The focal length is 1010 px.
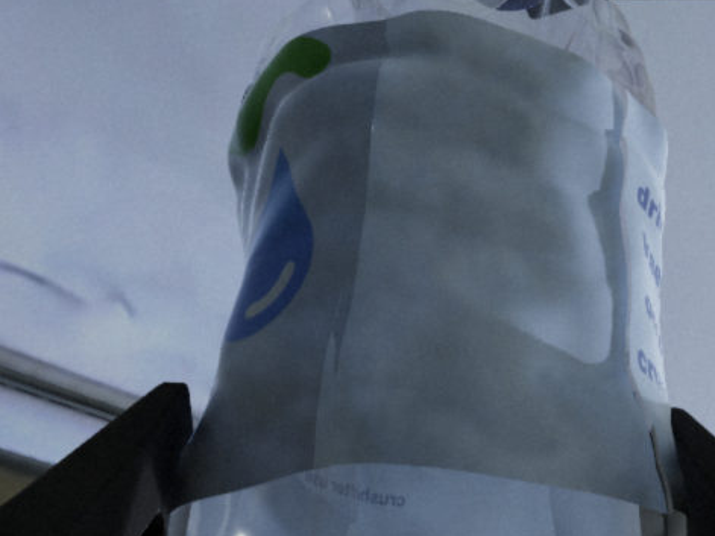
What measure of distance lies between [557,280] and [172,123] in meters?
0.523

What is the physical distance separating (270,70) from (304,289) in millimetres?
37

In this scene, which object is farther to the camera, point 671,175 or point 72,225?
point 671,175

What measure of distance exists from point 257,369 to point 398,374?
0.056 feet

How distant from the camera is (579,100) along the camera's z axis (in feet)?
0.381

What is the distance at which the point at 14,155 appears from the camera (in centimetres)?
54.6

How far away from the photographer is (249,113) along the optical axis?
131 mm

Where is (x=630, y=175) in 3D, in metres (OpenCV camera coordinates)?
(0.032, -0.011, 0.117)

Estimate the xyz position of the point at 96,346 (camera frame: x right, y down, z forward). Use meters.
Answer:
(-0.145, 0.044, 0.569)

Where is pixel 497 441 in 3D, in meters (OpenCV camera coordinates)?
(0.013, 0.016, 0.093)

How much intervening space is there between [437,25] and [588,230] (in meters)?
0.030

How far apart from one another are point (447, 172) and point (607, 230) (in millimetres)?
21

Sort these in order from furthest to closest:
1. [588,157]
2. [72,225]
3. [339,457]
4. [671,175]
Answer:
[671,175] > [72,225] > [588,157] > [339,457]

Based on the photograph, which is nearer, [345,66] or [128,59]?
[345,66]

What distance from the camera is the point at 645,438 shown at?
102 millimetres

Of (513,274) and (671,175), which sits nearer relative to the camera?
(513,274)

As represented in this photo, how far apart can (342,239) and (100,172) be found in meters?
0.494

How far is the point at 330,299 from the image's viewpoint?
4.01 inches

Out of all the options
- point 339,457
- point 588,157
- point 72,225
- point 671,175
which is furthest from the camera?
point 671,175

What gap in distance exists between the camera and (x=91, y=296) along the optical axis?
0.569 m

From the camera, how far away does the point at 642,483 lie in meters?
0.098

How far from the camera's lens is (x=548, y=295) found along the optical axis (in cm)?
10.3

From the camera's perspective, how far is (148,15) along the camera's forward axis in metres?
0.597
